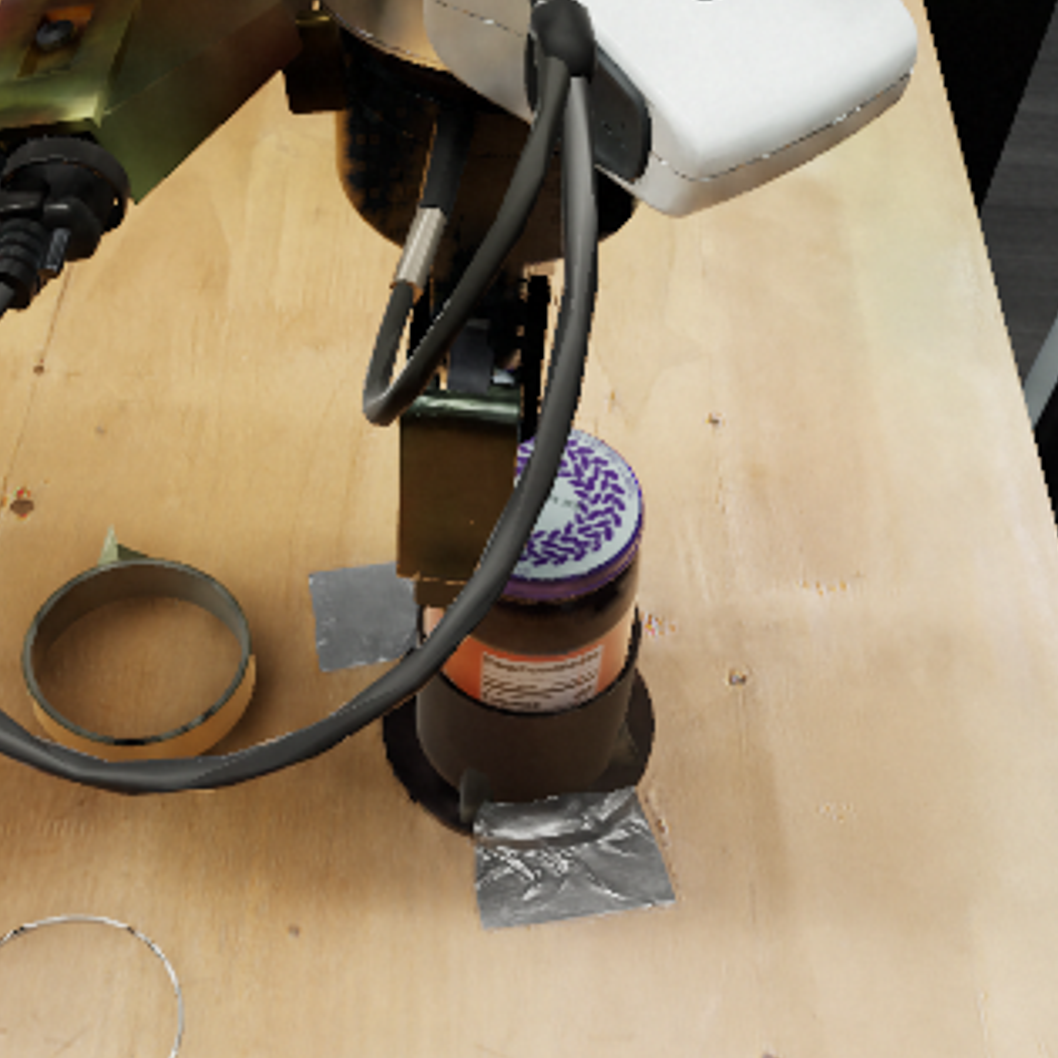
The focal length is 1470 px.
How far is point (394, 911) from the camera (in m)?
0.52
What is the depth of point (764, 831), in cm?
55.1
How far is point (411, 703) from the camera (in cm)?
56.4
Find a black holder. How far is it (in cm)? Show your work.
Pixel: (616, 733)
Endpoints: (396, 776), (647, 689)
Apparent size = √((647 - 396)² + (776 - 689)²) = 266 px
Real size ≈ 10.3 cm
Distance = focal length × real size / apparent size = 1470 × 10.3 / 266 = 56.9 cm
